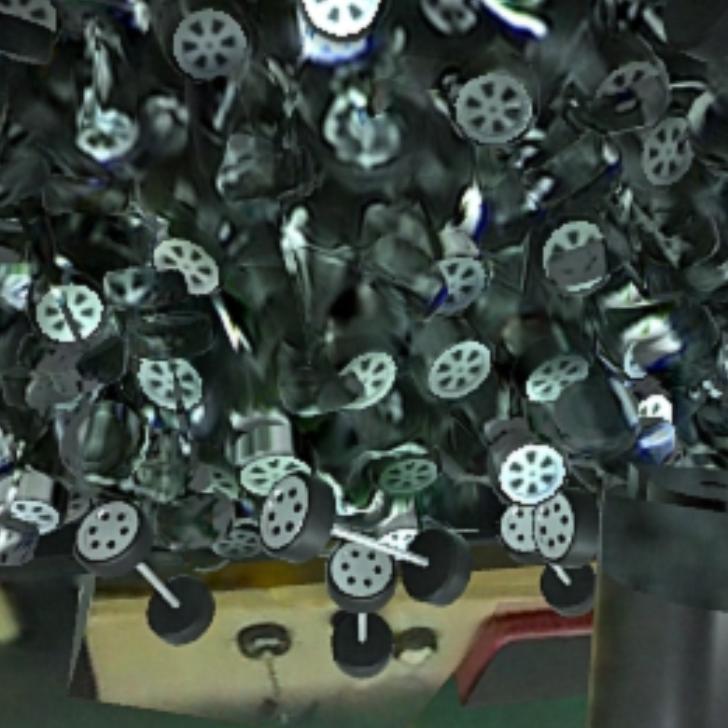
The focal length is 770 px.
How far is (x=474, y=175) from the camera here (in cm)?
17.8

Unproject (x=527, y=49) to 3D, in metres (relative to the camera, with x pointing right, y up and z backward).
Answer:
(0.036, 0.069, -0.166)

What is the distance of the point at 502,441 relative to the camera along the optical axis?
0.189 m

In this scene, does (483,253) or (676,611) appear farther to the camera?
(483,253)

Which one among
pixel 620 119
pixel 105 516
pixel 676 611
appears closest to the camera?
pixel 676 611

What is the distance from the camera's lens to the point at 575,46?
164 millimetres

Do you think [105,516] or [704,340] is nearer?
[704,340]

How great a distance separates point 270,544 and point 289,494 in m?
0.012

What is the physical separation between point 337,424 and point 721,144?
0.347 feet

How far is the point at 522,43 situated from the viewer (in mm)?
166

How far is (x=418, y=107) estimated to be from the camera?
0.167 metres

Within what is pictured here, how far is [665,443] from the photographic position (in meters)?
0.182

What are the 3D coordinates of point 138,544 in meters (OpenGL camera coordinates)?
(-0.057, -0.046, -0.199)

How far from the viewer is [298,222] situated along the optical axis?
168 millimetres

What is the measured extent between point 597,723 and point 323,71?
14.0 centimetres

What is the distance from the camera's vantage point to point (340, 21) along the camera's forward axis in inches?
6.29

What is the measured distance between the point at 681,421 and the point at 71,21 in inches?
7.28

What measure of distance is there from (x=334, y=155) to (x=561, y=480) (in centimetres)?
9.5

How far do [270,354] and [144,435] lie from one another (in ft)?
0.125

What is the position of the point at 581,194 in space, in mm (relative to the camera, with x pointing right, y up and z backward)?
(49, 38, -173)

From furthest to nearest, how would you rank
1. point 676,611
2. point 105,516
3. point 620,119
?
point 105,516 > point 620,119 > point 676,611

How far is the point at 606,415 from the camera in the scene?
0.178 meters
